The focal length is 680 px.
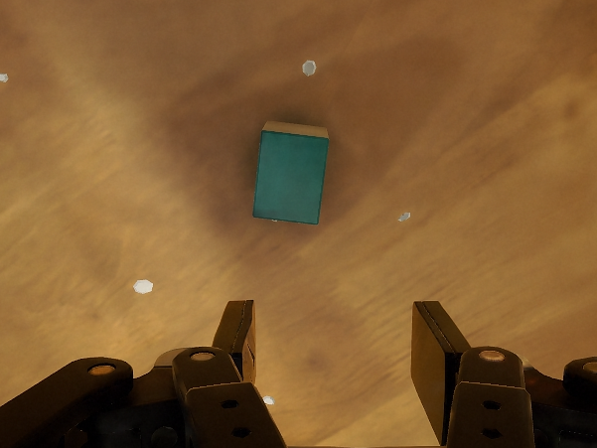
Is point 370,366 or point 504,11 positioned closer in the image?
point 504,11

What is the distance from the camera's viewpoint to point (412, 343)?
0.179 metres

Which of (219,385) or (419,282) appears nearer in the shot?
(219,385)

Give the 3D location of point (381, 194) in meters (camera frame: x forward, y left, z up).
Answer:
(0.271, -0.033, 0.012)

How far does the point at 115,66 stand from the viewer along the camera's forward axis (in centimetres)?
26.1

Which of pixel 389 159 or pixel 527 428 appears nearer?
pixel 527 428

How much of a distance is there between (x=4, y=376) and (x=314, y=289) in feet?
0.455

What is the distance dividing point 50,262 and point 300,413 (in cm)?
12.3

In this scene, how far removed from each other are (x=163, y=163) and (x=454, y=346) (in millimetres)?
159

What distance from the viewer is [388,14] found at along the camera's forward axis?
0.839ft

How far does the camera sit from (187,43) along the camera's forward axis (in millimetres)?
259

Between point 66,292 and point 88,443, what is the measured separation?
165mm

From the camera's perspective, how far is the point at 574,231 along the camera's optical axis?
0.898 ft

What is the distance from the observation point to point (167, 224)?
27.5cm

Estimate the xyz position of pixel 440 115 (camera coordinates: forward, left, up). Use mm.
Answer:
(264, -55, 42)

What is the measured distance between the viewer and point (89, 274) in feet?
0.920

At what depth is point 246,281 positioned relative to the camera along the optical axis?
0.920 feet
